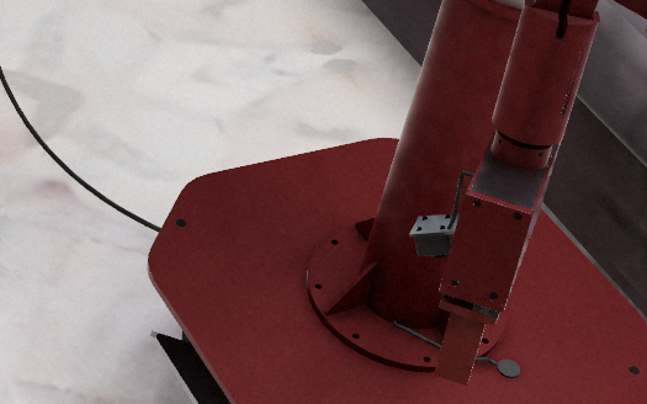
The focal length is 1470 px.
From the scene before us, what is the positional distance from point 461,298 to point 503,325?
2.860ft

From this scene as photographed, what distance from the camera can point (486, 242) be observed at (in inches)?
35.21

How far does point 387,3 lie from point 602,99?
2.094 ft

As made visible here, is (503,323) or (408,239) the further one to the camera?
(503,323)

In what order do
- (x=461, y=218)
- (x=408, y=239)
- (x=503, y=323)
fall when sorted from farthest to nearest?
(x=503, y=323), (x=408, y=239), (x=461, y=218)

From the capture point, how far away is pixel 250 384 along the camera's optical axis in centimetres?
163.0

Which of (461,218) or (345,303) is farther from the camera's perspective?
(345,303)

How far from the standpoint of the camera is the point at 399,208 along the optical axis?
165.0 cm

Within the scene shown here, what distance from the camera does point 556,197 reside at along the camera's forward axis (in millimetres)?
2309

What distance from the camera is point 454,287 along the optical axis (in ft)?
3.003

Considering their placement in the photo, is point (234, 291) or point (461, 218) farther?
point (234, 291)

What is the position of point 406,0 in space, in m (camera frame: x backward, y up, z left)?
(-2.565, 0.353, -0.145)

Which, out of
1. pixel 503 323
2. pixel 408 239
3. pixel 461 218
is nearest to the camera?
pixel 461 218

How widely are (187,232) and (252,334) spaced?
7.07 inches

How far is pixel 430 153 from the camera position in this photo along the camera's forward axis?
1.585m

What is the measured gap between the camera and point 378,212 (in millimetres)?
1702

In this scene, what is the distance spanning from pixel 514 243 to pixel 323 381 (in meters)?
0.796

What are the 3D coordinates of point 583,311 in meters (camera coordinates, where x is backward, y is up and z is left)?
(-1.841, -0.137, -0.328)

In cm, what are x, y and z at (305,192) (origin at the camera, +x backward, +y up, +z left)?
(-190.3, 1.2, 2.4)

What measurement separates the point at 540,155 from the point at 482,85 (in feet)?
1.959

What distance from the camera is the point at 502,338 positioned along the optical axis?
1772mm

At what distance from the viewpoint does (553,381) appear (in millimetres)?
1734

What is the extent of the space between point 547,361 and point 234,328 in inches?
14.97
